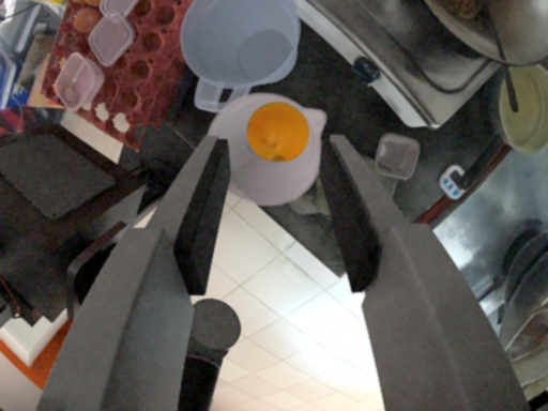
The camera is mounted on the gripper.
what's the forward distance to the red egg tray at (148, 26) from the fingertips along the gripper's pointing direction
About 13.4 inches

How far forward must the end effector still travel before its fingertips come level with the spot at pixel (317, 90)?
About 16.7 inches

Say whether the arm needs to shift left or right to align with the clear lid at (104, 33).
Left

